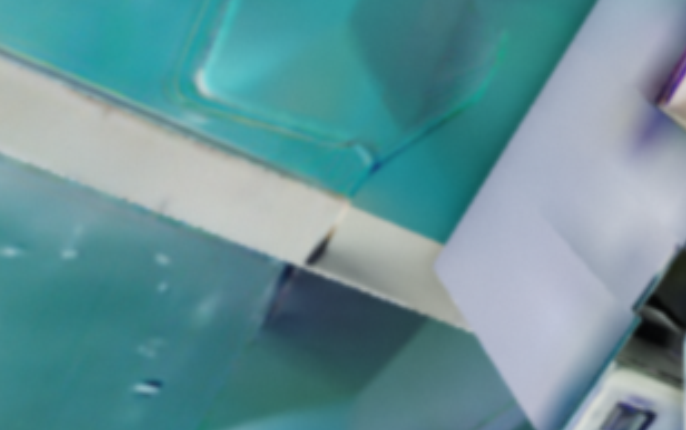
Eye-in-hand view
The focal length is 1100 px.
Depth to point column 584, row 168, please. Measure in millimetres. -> Around 459 mm.
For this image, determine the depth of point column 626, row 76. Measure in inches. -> It's roughly 18.0 in from the lens.
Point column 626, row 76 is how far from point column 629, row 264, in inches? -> Around 3.6 in.
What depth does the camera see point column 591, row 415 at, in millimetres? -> Depth: 413 mm.
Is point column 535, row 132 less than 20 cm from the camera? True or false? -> False.
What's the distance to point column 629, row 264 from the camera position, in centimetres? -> Depth: 41.0 cm.
